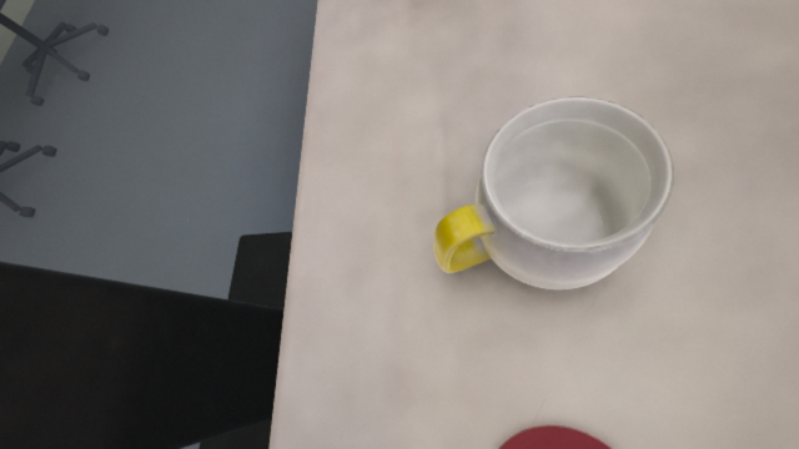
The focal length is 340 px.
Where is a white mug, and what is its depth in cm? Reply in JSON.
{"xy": [608, 176], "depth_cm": 21.5}
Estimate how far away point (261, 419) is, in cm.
40.6
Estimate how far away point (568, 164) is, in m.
0.23
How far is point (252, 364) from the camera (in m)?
0.39
